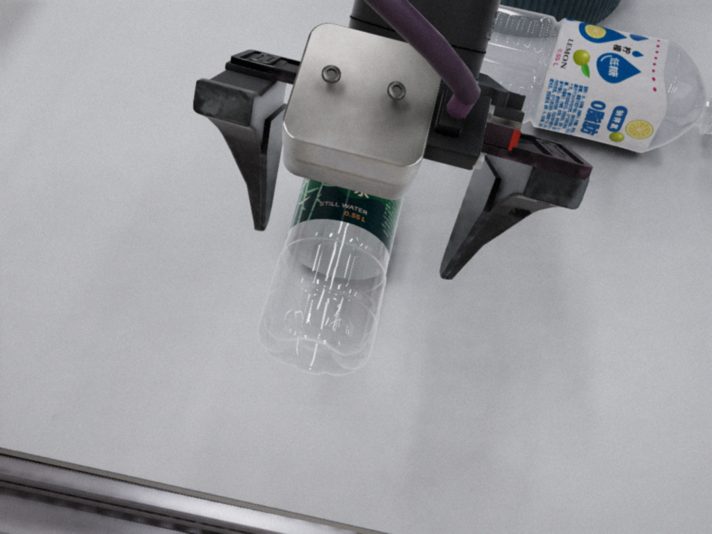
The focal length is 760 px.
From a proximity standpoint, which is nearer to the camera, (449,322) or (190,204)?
(449,322)

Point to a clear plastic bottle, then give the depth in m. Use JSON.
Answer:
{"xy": [345, 250], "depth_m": 0.413}

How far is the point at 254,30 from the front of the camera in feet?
1.972

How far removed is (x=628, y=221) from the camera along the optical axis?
19.82 inches

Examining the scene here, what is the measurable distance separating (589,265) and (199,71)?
0.319 meters

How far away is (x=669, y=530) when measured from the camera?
39.7 cm

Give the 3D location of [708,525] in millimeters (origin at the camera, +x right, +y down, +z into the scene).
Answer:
(185, 136, 399)

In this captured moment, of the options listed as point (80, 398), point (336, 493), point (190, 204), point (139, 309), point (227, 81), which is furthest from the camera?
point (190, 204)

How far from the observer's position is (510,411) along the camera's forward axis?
1.417ft

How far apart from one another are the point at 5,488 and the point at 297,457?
18.6 cm

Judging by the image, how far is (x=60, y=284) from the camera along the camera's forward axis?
47.6 centimetres

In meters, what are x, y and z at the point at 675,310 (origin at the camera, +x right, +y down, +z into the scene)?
(0.197, 0.027, 0.468)

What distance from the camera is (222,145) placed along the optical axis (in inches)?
21.15

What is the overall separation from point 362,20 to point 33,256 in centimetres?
29.9

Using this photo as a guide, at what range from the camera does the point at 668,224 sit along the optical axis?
50.2 centimetres

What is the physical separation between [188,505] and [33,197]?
0.238 m

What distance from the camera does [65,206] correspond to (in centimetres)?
50.8

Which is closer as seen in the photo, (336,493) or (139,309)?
(336,493)
